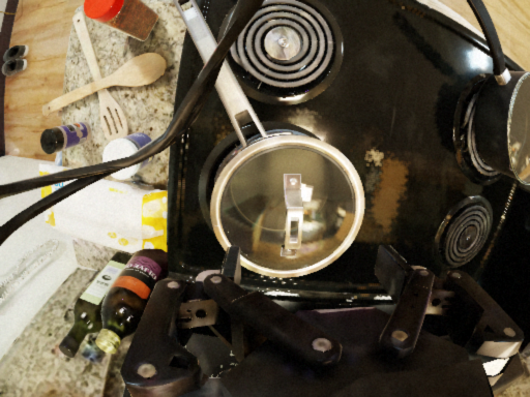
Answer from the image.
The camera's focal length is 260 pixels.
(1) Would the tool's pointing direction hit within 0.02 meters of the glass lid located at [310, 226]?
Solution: No
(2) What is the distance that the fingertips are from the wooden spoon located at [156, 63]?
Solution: Around 0.401 meters
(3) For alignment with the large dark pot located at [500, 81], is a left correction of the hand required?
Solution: No
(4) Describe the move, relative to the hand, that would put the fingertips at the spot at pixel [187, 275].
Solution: Left: 0.173 meters / down: 0.178 meters / forward: 0.261 meters
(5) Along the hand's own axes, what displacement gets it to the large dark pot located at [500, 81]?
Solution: Right: 0.361 meters / up: 0.197 meters / forward: 0.155 meters
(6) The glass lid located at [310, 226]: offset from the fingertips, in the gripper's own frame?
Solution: Right: 0.022 meters / down: 0.024 meters / forward: 0.115 meters
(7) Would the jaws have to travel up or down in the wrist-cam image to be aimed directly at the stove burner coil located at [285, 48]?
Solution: Up
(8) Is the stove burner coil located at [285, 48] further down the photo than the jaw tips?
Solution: No
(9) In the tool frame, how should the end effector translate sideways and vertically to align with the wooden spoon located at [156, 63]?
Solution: Left: 0.212 meters / up: 0.208 meters
